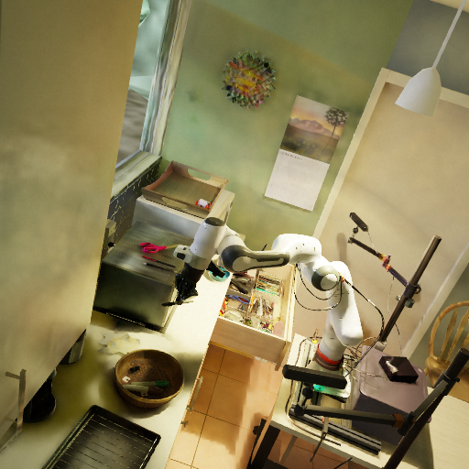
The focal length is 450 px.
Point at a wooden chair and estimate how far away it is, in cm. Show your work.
Pixel: (434, 363)
Edges: (428, 375), (459, 302)
Apparent size = √((459 − 428)² + (375 − 302)²) = 79 px
Real size ≈ 46.8 cm
Depth = focal length × real size / apparent size = 450 × 46.8 / 79 = 266.6 cm
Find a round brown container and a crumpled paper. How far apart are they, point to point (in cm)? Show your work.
Round brown container: pixel (164, 370), depth ≈ 170.5 cm
Crumpled paper: pixel (114, 341), depth ≈ 175.9 cm
Difference across the image ≈ 22.5 cm
Depth difference = 175.9 − 170.5 = 5.4 cm
Total distance = √(difference across the image² + depth difference²) = √(22.5² + 5.4²) = 23.1 cm
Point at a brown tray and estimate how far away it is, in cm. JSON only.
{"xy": [170, 182], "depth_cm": 249.8}
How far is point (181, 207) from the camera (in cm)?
226.8
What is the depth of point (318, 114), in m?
2.49
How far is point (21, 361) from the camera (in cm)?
85.0
